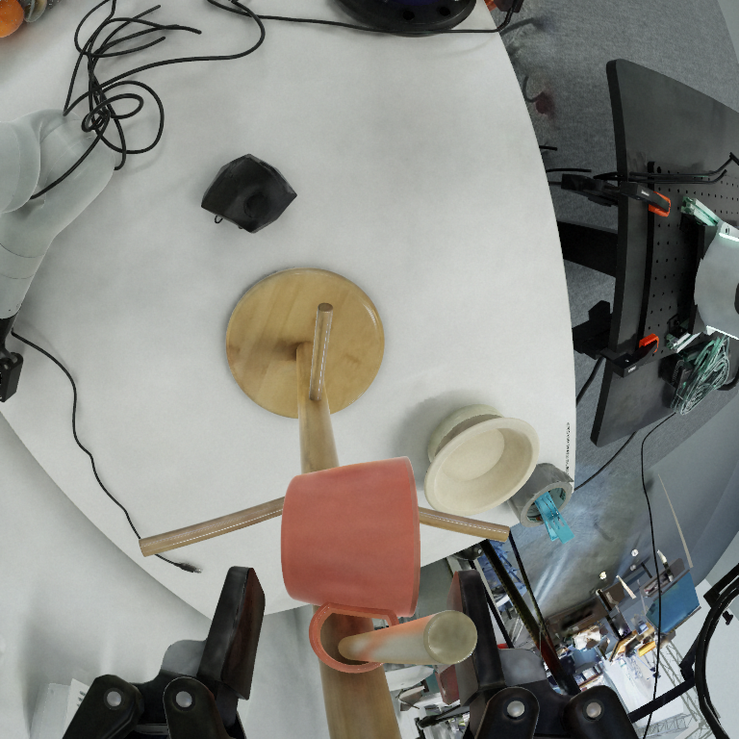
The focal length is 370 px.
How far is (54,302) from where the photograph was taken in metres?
0.295

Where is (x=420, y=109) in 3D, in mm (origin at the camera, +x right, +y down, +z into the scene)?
(50, -252, 293)

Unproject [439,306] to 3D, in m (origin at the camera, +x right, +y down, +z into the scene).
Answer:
(0.075, -0.068, 0.387)

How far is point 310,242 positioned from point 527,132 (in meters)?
0.266

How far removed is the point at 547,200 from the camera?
1.161 ft

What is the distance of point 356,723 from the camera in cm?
7.5

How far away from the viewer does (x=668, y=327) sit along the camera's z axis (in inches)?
17.36

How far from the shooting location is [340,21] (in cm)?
23.8

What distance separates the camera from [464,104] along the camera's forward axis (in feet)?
0.968

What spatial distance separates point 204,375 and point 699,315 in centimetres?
69.1

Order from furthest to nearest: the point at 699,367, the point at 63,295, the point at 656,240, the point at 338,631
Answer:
the point at 699,367 > the point at 656,240 > the point at 63,295 > the point at 338,631

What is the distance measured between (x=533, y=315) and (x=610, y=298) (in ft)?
4.041

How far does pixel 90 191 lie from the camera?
232 mm

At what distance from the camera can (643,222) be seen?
0.367 meters

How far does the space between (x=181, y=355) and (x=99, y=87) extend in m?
0.274

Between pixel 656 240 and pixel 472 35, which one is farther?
pixel 656 240

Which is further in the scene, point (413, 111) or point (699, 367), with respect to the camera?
point (699, 367)
